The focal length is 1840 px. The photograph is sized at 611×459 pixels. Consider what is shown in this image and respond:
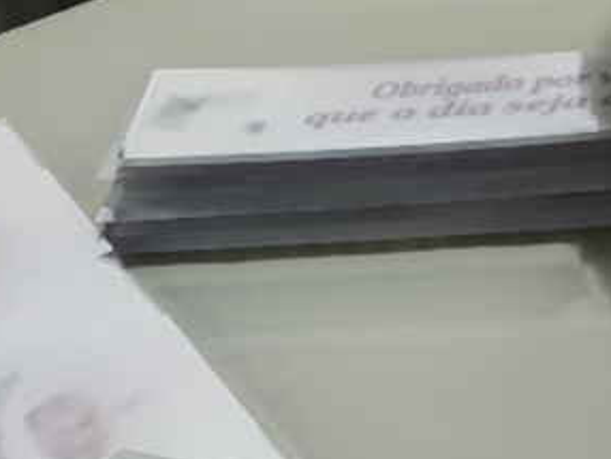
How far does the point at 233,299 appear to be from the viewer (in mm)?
249

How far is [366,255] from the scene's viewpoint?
252mm

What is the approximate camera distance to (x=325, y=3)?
31.8 cm

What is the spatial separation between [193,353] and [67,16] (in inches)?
4.62

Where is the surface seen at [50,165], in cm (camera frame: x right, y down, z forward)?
(-4.0, -1.0, 28.9)

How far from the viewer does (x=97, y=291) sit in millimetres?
249

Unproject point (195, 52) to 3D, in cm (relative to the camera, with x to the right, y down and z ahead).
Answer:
(-1.9, -3.0, 31.2)

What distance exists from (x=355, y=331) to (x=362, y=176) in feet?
0.076

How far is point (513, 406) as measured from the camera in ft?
0.723

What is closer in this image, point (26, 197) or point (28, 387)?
point (28, 387)

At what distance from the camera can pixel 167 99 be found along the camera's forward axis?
0.260 m

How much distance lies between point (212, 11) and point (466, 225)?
9.1 centimetres

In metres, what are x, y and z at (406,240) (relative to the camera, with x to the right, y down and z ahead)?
(0.014, 0.001, 0.254)

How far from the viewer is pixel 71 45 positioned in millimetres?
323

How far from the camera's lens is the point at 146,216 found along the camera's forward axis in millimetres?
257

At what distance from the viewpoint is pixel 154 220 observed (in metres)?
0.261

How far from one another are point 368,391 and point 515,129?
0.041 m

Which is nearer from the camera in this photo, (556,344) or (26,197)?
(556,344)

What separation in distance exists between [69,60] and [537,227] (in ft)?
0.345

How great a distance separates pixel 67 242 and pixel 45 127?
44 mm
